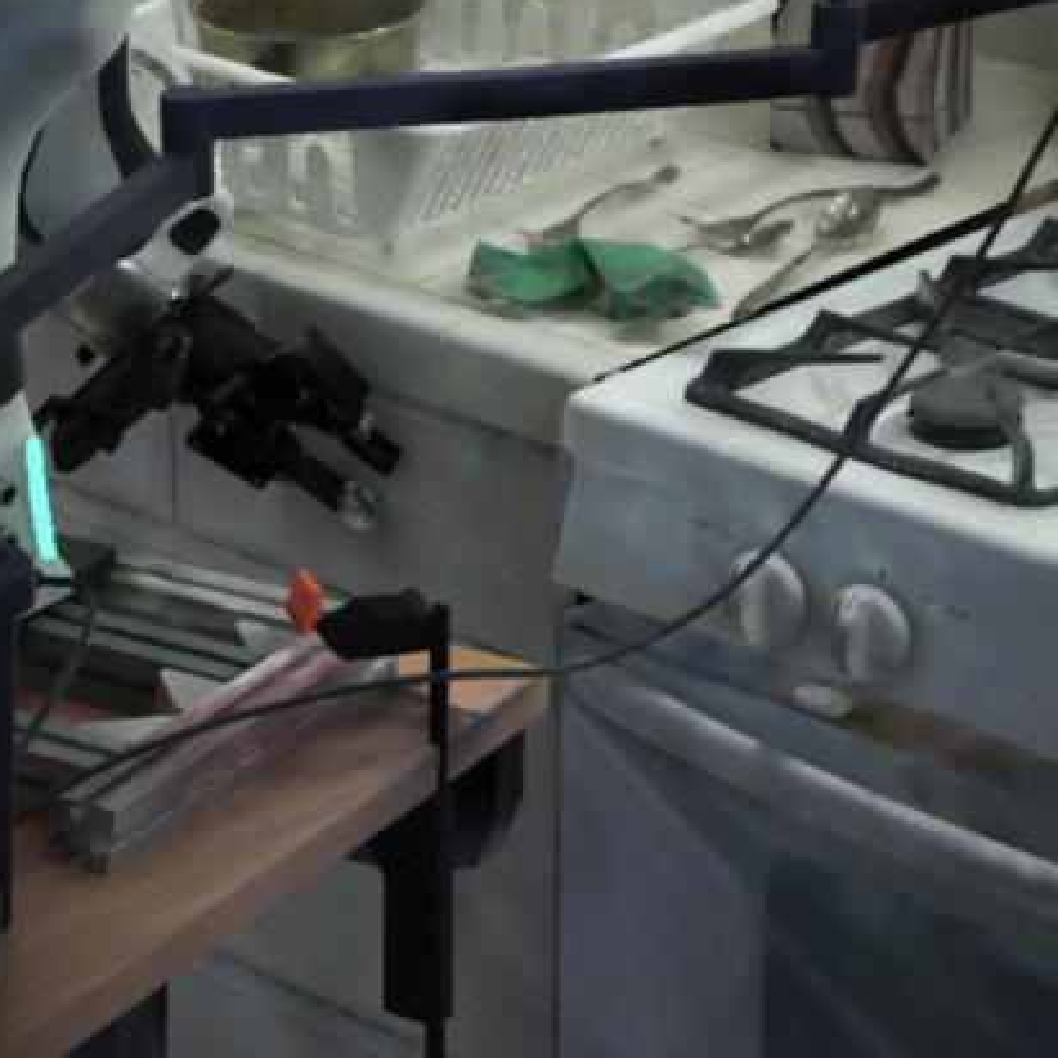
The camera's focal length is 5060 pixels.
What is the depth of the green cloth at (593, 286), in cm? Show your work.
Actual span ≈ 4.6 cm
Edges: (592, 313), (596, 239)
Span in the image = √((596 - 592)² + (313 - 239)²) = 74 px
Depth = focal length × actual span / span in the image = 5060 × 4.6 / 74 = 314.5 cm
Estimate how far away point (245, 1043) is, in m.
3.45
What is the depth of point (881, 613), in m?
2.81
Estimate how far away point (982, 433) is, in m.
2.94
